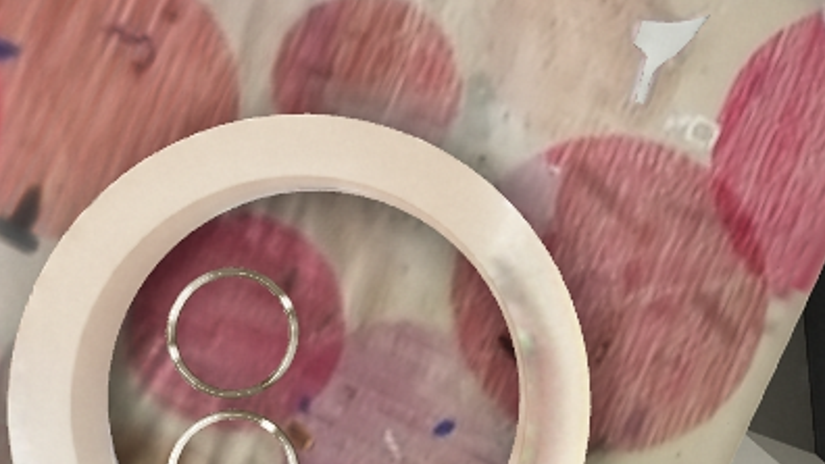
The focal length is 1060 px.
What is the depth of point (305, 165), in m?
0.183
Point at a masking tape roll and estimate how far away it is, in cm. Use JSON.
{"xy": [480, 221], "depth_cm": 18.3}
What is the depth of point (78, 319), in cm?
18.1
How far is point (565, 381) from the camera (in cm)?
18.2
